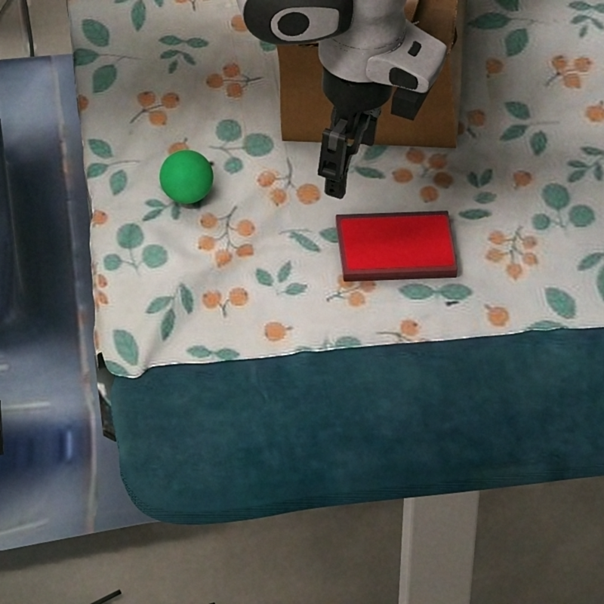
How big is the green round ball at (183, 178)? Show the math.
Real size ≈ 5.9 cm
Opposite edges: (167, 195), (205, 157)
Size in the image = sqrt((205 - 167)^2 + (195 - 157)^2) = 54 px
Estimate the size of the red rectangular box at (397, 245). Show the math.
Real size ≈ 12.8 cm
Opposite edges: (339, 248), (453, 244)
Size in the image = sqrt((453 - 339)^2 + (248 - 244)^2) = 114 px
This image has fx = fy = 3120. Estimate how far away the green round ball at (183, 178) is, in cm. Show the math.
Depth = focal length * real size / size in the image = 3120 * 5.9 / 54 = 340.9 cm
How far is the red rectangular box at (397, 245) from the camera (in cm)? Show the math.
Depth = focal length * real size / size in the image = 3120 * 12.8 / 114 = 350.3 cm
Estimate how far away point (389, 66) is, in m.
3.211
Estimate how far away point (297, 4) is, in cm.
311.7
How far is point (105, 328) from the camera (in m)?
3.413
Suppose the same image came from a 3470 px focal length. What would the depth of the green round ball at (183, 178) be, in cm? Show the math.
Depth = focal length * real size / size in the image = 3470 * 5.9 / 54 = 379.1 cm
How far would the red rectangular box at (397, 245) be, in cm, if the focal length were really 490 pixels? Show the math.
Depth = focal length * real size / size in the image = 490 * 12.8 / 114 = 55.0 cm
